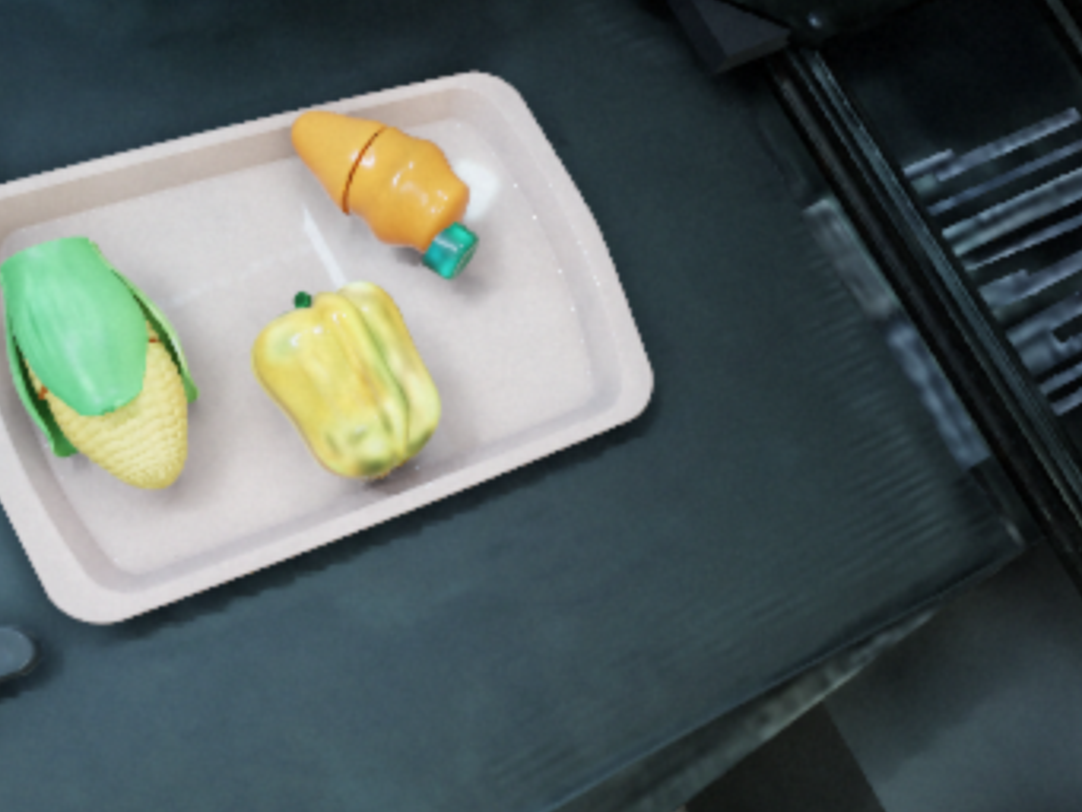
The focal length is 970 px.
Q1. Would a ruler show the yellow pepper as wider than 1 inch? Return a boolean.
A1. True

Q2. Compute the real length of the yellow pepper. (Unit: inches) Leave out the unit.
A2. 2.5

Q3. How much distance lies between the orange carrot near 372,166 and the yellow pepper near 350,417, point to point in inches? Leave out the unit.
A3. 3.6

